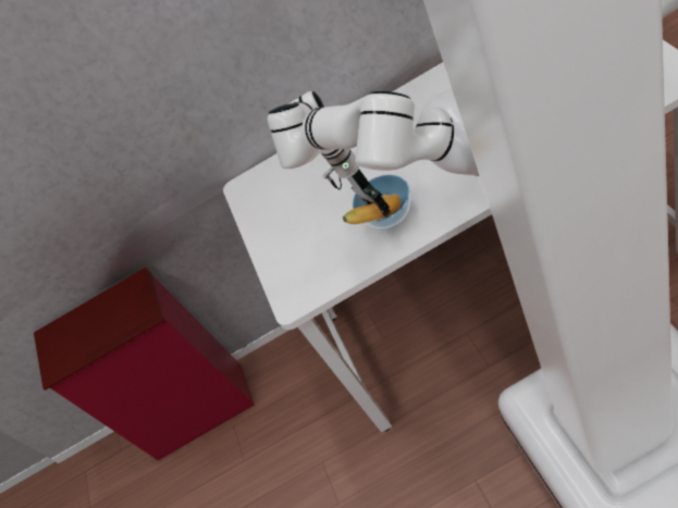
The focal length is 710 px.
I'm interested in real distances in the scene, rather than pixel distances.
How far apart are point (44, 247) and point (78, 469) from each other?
1.02 m

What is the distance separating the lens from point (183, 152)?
1996 mm

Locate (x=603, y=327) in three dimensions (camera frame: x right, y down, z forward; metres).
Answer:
(0.432, 0.121, 1.150)

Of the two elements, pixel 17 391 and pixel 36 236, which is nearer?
pixel 36 236

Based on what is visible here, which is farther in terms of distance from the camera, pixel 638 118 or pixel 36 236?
pixel 36 236

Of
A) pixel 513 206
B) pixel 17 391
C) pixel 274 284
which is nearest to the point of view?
pixel 513 206

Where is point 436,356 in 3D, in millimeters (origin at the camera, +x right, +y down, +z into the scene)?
(327, 341, 2351)

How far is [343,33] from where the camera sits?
1.94 meters

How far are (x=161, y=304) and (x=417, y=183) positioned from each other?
2.838 feet

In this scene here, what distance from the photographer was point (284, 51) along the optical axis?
1910mm

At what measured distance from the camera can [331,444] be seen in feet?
7.55

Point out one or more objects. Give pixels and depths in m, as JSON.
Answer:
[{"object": "red box", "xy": [169, 381], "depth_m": 2.255}, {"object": "yellow banana", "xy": [357, 218], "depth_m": 1.645}]

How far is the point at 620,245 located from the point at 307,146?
0.52 metres

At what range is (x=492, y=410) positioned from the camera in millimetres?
2167

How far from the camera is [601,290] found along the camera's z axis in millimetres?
1073

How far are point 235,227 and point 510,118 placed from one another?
5.082 feet

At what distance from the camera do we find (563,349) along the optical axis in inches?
46.01

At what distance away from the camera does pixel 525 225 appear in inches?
37.29
